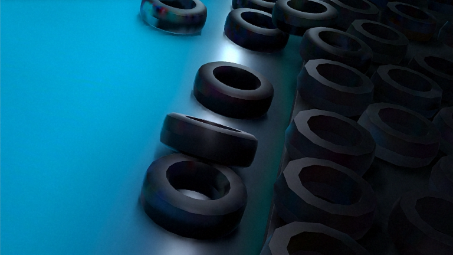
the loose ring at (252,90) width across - 3.5 cm
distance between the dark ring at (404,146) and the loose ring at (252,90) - 7.1 cm
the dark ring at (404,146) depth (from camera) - 27.3 cm
